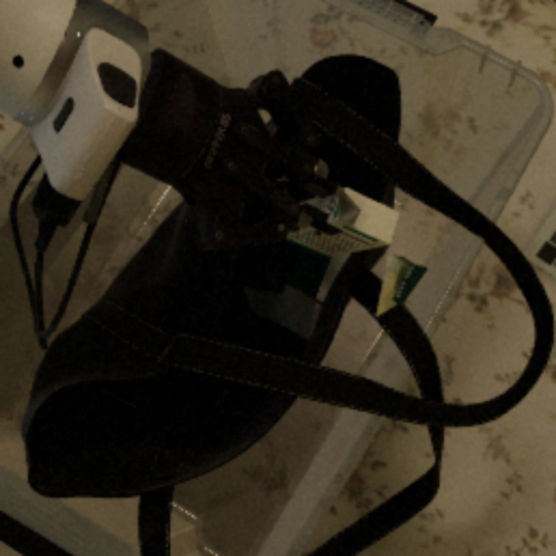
how far away is the black bag seen at 164,332 from the camera in this shot
Report lengths in centimetres. Format: JSON

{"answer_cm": 77.3}

how far away is pixel 365,136 from the camera in this shot
Report lengths in centimetres. Format: JSON

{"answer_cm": 70.0}

how far away is pixel 485,227 from the camera in this shot
Report lengths in centimetres. Format: JSON

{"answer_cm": 72.2}

